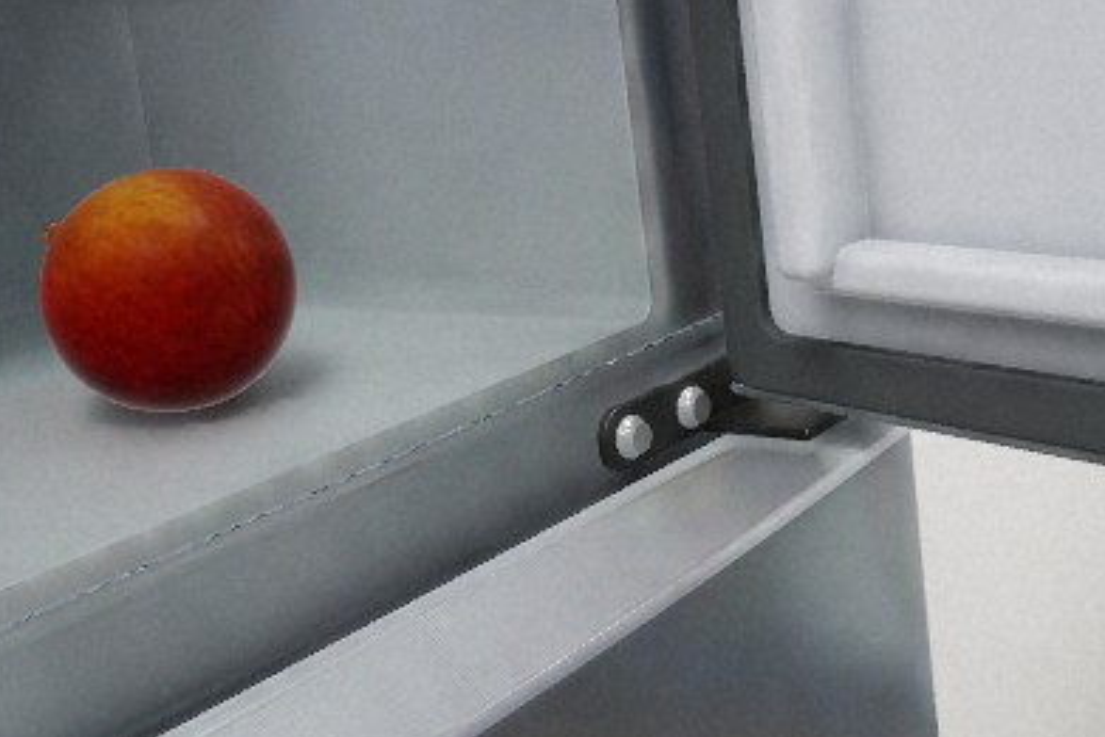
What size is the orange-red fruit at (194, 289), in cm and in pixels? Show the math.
True size ≈ 7.0 cm
Edge pixels: (39, 289), (296, 289)
Apparent size = 296 − 39 = 257 px
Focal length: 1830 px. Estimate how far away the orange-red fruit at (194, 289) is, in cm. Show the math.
Depth = focal length × true size / apparent size = 1830 × 7.0 / 257 = 49.8 cm
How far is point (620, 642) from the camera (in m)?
0.459
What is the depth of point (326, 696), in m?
0.433
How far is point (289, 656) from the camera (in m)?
0.465
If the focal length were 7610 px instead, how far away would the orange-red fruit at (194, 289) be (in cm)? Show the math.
Depth = focal length × true size / apparent size = 7610 × 7.0 / 257 = 207.3 cm
